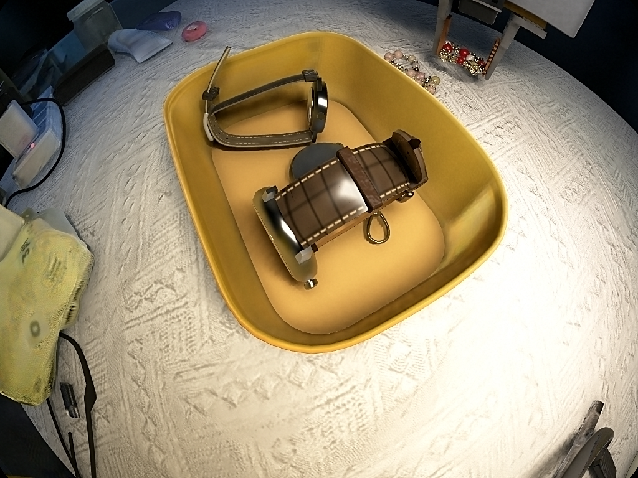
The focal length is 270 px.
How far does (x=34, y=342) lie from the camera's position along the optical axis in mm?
83

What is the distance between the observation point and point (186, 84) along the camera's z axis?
12.3cm

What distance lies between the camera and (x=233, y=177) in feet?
0.48

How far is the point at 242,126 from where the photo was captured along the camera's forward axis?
0.16 metres

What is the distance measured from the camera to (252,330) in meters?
0.07

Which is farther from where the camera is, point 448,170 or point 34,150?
point 34,150

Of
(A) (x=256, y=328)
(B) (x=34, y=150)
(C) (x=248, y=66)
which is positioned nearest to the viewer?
(A) (x=256, y=328)

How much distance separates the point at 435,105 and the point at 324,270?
0.310 ft

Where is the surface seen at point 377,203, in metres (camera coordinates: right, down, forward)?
(0.017, -0.010, 0.077)

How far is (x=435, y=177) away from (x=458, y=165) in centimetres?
1.7

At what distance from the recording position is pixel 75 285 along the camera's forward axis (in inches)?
4.65

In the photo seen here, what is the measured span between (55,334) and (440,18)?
13.28 inches

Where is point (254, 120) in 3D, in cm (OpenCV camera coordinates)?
(-4.3, -8.0, 16.7)

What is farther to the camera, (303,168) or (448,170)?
(303,168)

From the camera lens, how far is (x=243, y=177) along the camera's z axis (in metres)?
0.15

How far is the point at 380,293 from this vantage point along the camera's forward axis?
122 millimetres

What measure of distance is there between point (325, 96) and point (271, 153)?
4.8 centimetres
